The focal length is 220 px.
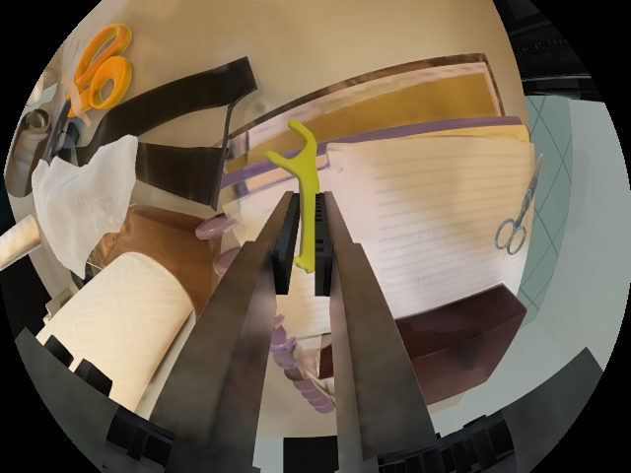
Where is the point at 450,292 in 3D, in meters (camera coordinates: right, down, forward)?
(0.105, 0.043, 0.145)

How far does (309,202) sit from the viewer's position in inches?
3.78

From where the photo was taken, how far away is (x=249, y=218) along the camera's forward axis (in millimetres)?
121

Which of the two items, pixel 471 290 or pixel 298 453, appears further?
pixel 298 453

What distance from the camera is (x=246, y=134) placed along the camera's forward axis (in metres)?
0.110

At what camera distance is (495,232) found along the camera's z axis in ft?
0.403

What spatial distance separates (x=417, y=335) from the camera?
134mm

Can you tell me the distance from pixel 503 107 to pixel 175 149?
0.224 meters

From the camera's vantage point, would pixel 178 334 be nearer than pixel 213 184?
No

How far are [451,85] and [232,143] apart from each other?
0.136 m

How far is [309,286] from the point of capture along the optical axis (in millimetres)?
141

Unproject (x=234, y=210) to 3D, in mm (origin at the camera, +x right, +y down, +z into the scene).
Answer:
(-46, -15, 119)

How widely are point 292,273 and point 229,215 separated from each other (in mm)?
53

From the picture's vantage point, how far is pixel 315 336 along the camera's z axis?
0.524 ft

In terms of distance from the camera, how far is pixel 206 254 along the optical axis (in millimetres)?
131

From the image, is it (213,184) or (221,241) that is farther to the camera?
(221,241)

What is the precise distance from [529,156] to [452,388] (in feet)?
0.710
